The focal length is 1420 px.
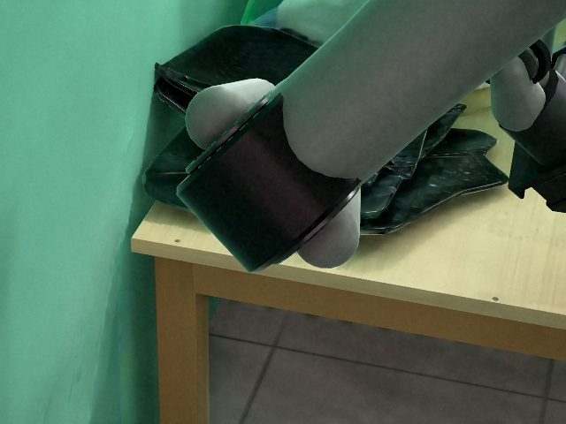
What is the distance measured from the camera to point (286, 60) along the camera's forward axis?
1.41 metres

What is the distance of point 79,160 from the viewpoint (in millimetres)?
1143

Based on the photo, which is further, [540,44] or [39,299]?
[39,299]

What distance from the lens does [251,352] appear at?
5.297 feet

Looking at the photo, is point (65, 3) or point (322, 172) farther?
point (65, 3)

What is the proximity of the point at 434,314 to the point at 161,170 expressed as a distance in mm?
280

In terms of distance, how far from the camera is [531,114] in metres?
1.00

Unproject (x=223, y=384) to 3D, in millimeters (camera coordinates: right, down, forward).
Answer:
(-66, 190, 1567)

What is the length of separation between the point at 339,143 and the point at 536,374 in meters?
0.94

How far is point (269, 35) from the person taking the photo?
1439 mm

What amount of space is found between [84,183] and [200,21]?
31.0 centimetres

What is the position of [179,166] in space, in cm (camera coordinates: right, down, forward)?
(-9.5, -4.2, 131.0)

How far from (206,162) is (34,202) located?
377 mm

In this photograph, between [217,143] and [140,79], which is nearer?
[217,143]

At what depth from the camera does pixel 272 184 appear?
71.4 centimetres

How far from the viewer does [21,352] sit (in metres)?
1.09

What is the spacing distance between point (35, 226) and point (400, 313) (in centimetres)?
34.4

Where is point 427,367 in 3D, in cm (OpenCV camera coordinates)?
(16.3, 17.5, 160.0)

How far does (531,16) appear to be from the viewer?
2.276 feet

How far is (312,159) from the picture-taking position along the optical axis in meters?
0.71

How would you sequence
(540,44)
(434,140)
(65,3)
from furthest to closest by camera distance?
(434,140), (65,3), (540,44)

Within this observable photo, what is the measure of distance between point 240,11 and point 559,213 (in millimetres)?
447

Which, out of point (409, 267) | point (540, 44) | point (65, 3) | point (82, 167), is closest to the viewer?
point (540, 44)
